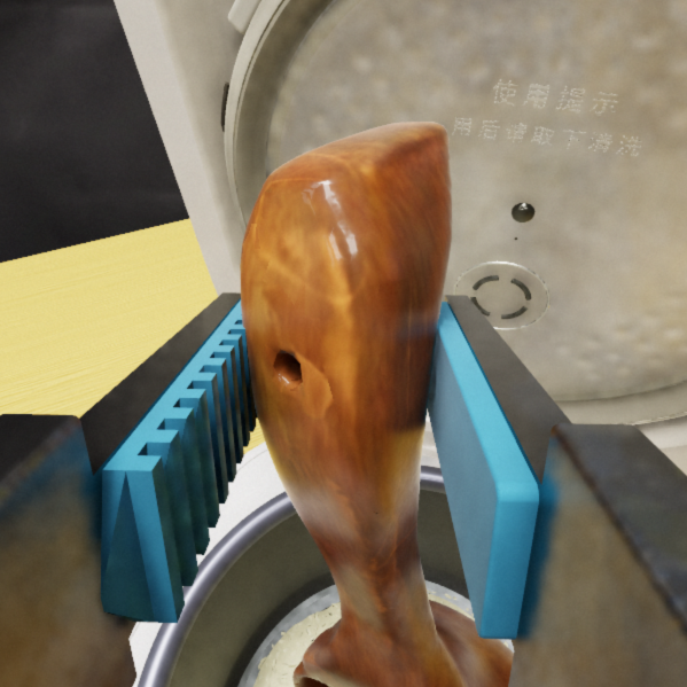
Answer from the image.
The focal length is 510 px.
the depth at the brown wooden spoon at 389,204?
(A) 11.0 cm (B) 5.8 cm
(B) 5.8 cm

Checking: how far is the spot at pixel 301,606 from the brown wooden spoon at 389,204?
(A) 31.4 cm (B) 21.6 cm (C) 14.9 cm
(A) 31.4 cm

How far off is the spot at pixel 315,493 from whoever took this picture?
(A) 7.5 cm (B) 5.0 cm
(A) 7.5 cm

In this image, which is closer: the spot at pixel 168,139 or the spot at pixel 33,249?
(A) the spot at pixel 168,139 (B) the spot at pixel 33,249
(A) the spot at pixel 168,139

